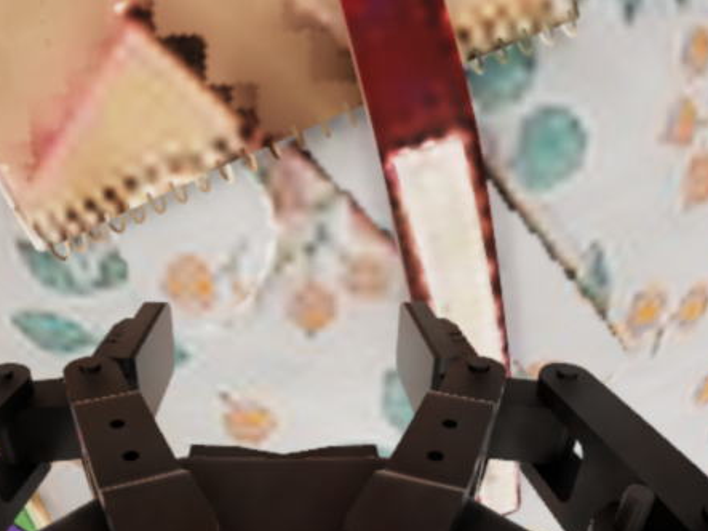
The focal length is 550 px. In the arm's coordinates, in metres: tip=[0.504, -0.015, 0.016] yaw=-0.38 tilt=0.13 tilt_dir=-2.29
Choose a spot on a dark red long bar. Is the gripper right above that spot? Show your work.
Dark red long bar: pixel (408, 45)
Where the gripper would land: (292, 260)
Offset right in the image ~ 0.033 m
Offset up in the image ~ 0.078 m
Image right, in the arm's axes = (cos(yaw), sin(yaw)) = (cos(-0.38), sin(-0.38)) = (0.929, -0.371)
Image up, in the arm's axes = (-sin(yaw), cos(yaw)) = (0.371, 0.929)
Move = offset right * image right + offset up * image up = 0.033 * (0.929, -0.371) + 0.078 * (0.371, 0.929) = (0.060, 0.060) m
Goal = tip + move = (0.504, -0.015) + (0.060, 0.060) = (0.564, 0.045) m
Distance to move = sqrt(0.060**2 + 0.060**2) = 0.085 m
Lined up (within 0.02 m)? 0.085 >= 0.02, so no
